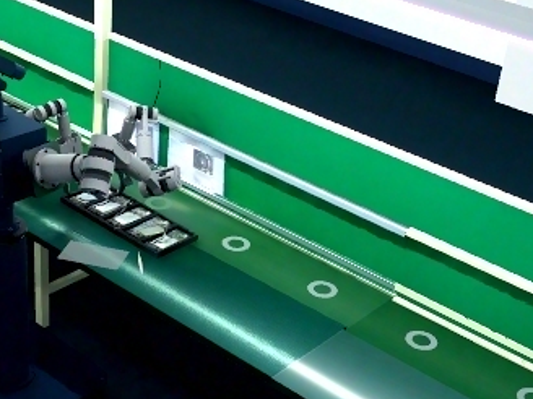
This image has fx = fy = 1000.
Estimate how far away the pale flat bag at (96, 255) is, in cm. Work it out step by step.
True span: about 20.5 cm
Edges: (63, 249), (123, 260)
Apparent span = sqrt((123 - 63)^2 + (260 - 249)^2) = 61 px
Distance from the camera = focal length * true span / apparent span = 1000 * 20.5 / 61 = 336.1 cm
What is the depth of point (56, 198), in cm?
360.5
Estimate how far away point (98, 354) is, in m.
4.012
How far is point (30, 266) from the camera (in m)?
4.525
